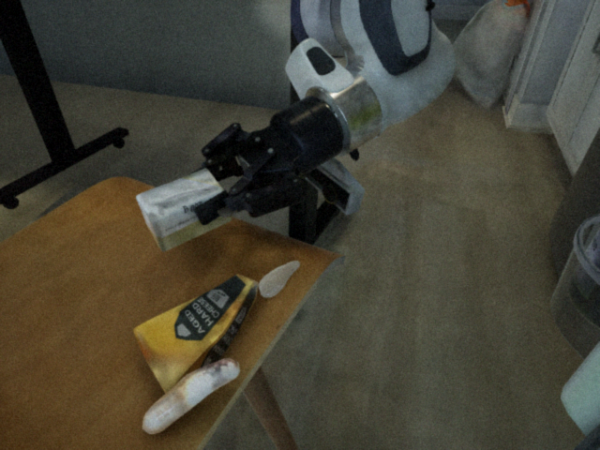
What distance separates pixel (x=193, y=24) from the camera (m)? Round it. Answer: ~2.04 metres
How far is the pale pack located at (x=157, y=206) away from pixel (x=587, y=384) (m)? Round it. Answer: ~0.38 metres
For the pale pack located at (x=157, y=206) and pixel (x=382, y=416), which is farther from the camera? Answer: pixel (x=382, y=416)
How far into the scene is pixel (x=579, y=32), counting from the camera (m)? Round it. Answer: ~1.65 metres
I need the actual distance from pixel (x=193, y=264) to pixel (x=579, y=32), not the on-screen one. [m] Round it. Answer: ~1.97 metres
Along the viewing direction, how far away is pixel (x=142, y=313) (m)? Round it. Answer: ~0.39 metres
